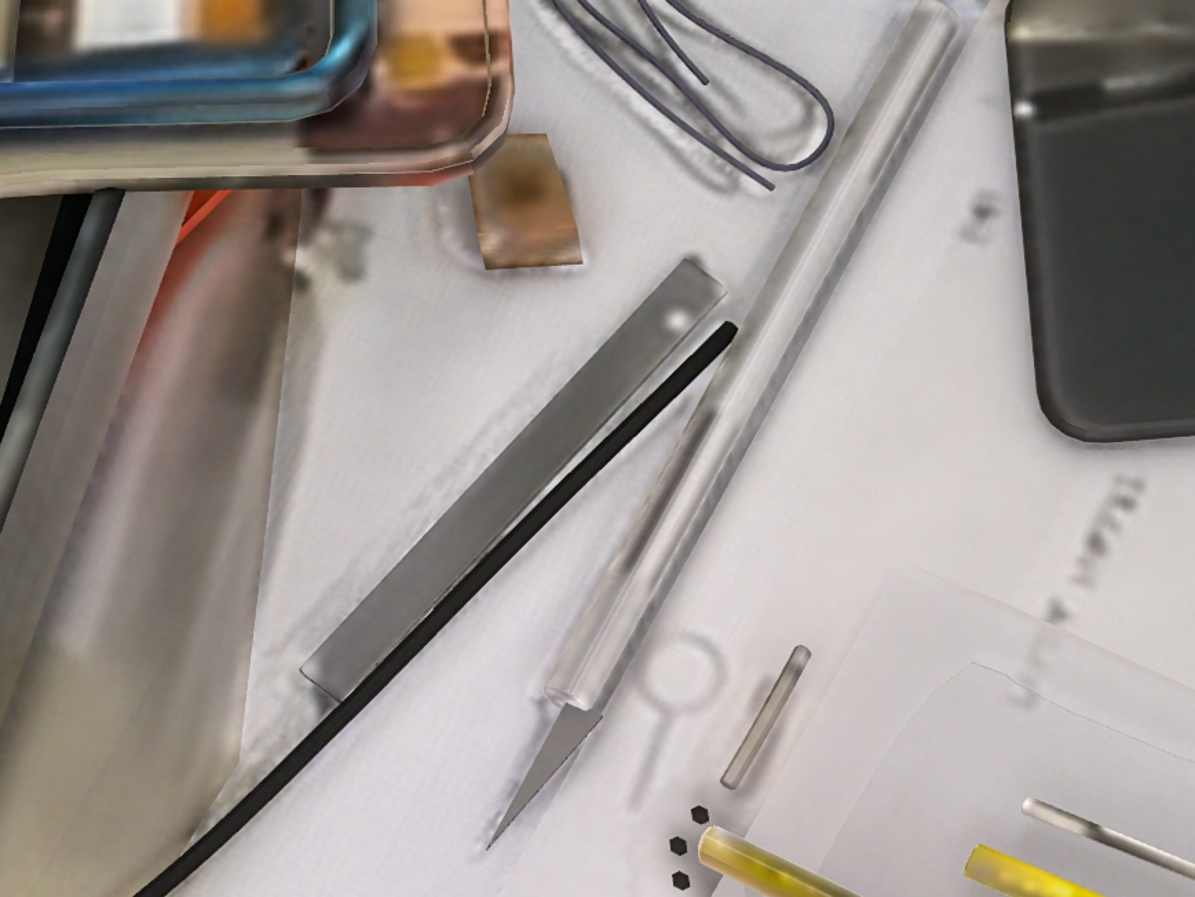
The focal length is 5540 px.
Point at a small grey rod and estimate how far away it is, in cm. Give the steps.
Position in the image: (748, 754)
Opposite edges: (726, 787), (805, 647)
Size in pixels = sqrt((805 - 726)^2 + (787 - 647)^2) = 161 px
Physical size: about 2.3 cm
Distance from the camera = focal length * physical size / size in pixels = 5540 * 2.3 / 161 = 79.1 cm
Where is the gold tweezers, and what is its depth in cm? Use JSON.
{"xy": [775, 881], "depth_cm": 71.8}
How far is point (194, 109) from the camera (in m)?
0.720
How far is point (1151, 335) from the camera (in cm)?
77.2
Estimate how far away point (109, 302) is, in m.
0.742
